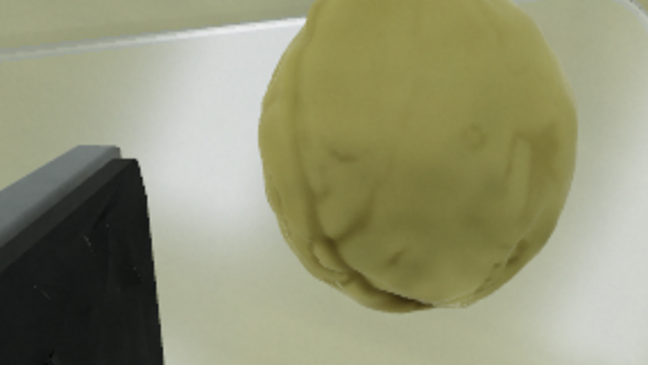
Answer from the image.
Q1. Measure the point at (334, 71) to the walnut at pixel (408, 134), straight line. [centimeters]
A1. 1.1 centimetres.

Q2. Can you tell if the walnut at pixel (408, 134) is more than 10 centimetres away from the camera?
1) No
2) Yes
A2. 1

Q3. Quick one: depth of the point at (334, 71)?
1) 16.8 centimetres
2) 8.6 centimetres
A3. 2

